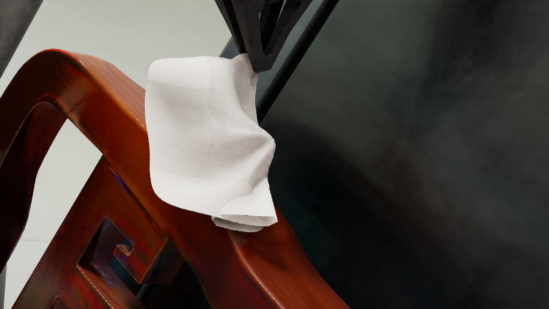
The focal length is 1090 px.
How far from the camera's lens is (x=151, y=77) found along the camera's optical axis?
751mm

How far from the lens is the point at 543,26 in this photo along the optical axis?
2.612ft

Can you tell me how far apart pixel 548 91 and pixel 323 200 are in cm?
20.9

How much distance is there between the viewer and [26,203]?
0.905 meters

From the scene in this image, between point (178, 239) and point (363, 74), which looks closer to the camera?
point (178, 239)

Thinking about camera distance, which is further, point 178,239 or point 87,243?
point 87,243

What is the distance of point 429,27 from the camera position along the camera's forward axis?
854 millimetres

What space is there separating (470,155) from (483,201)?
3.7 cm

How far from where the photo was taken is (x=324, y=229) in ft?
2.940

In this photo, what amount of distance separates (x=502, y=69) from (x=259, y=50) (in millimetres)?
182

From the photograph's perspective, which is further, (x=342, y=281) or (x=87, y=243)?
(x=342, y=281)

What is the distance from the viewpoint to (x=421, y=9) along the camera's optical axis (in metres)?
0.860

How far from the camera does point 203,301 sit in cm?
96.6

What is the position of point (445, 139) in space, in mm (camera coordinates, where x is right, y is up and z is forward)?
(131, 12, 836)

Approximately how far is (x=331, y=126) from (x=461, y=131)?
0.395ft

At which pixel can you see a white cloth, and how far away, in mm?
(194, 126), 738 mm

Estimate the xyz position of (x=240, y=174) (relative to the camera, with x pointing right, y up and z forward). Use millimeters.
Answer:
(-23, -14, 745)

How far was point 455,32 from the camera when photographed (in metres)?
0.840
